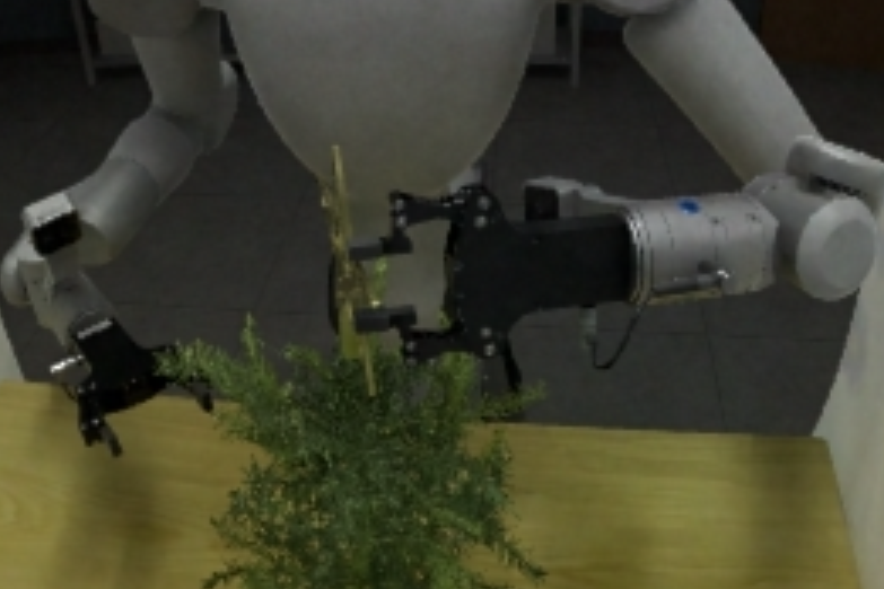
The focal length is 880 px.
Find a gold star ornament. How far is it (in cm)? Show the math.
Location: (357, 279)
Opposite edges: (332, 145), (370, 395)
Size in pixels = sqrt((370 - 332)**2 + (395 - 145)**2) = 253 px
True size ~ 14.2 cm
Distance = focal length * true size / size in pixels = 880 * 14.2 / 253 = 49.4 cm
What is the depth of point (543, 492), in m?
0.867
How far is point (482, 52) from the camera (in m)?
0.710
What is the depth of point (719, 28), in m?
0.681
